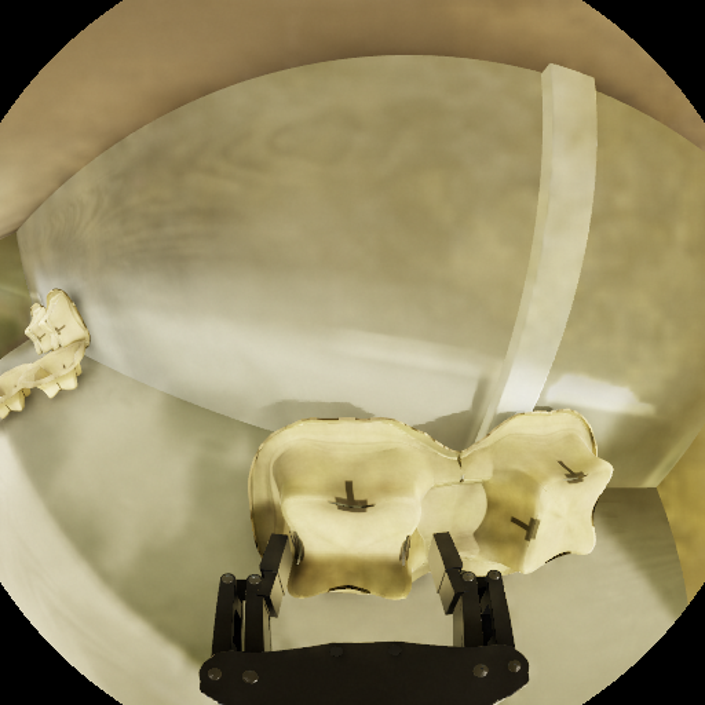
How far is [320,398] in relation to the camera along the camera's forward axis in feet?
0.698

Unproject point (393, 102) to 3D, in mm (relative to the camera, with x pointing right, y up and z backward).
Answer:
(20, 124, -105)

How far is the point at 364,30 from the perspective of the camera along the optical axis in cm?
7.0

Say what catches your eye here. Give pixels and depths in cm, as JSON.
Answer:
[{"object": "tan cup carrier", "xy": [309, 459], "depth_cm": 13.0}]

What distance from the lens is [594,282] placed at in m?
0.115

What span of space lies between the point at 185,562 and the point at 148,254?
243mm

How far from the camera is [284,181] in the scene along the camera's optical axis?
0.141 metres

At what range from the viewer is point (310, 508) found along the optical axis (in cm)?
10.2

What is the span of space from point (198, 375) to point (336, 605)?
0.735ft

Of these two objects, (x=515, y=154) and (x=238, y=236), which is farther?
(x=238, y=236)

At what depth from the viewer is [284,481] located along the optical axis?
0.119 m

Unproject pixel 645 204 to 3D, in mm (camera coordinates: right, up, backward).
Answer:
(156, 79, -82)

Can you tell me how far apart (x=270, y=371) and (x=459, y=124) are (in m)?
0.202

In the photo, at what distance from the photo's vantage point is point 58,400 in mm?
252

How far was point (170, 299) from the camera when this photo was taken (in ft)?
0.701

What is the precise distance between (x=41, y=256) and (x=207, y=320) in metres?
0.474

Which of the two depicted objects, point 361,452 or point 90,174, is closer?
point 361,452
